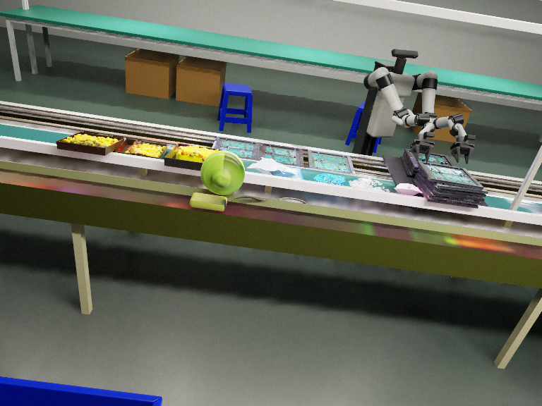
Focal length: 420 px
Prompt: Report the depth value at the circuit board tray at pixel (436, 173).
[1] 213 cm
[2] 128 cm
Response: 1

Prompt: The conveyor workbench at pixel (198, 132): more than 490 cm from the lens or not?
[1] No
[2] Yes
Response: 1

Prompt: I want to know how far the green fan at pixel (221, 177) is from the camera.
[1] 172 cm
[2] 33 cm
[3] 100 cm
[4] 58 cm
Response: 1

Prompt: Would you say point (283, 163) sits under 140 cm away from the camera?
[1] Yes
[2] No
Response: 2

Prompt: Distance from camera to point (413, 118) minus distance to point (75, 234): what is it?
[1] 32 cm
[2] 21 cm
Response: 1

